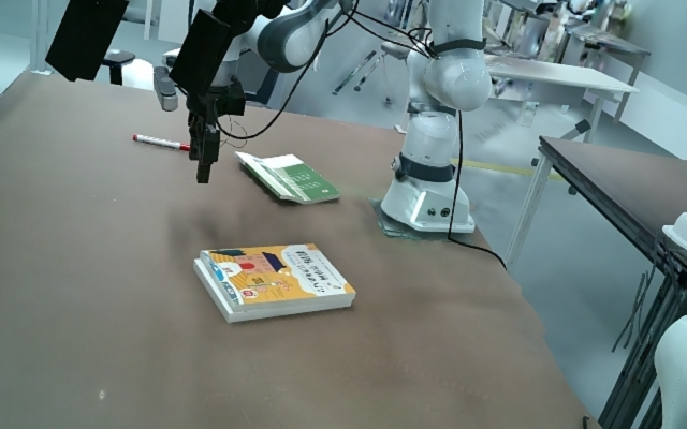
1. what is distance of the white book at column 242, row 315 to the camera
1.14 m from the camera.
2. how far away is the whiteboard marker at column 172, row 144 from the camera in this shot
The whiteboard marker at column 172, row 144 sits about 1.72 m away.
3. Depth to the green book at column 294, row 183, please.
That's 1.68 m.
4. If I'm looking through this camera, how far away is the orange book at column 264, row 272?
The depth is 1.24 m.
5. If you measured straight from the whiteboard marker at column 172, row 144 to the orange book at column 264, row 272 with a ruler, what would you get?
Close to 0.63 m.
